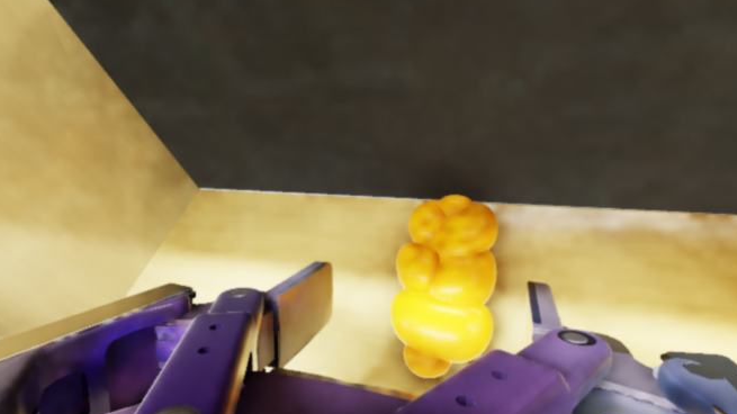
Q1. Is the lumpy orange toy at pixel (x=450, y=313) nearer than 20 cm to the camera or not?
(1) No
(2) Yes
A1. 2

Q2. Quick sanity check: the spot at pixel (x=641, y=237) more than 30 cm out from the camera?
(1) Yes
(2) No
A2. 2

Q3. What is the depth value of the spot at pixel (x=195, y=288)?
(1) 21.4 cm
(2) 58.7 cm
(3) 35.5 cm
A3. 1

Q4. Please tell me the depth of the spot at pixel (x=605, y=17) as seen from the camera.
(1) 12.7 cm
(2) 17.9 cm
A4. 1

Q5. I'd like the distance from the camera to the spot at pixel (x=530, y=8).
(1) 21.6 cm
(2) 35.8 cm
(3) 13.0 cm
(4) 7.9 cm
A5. 3

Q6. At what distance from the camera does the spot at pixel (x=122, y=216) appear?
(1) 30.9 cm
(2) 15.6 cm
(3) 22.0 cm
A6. 3

